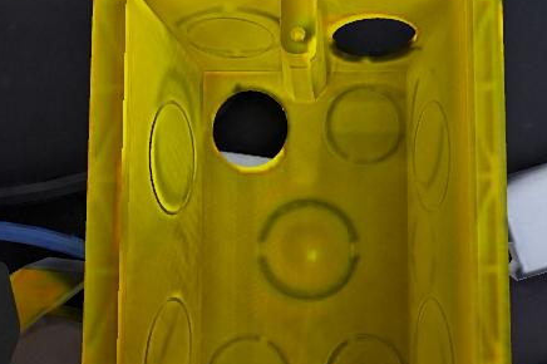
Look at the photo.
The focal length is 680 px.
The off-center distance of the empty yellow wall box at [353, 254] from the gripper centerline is 1.2 cm to the right.
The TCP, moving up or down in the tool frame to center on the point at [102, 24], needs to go 3.5 cm up.
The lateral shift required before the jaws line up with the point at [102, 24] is 3.5 cm to the left.
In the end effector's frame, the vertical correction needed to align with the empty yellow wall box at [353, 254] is 2.5 cm down.
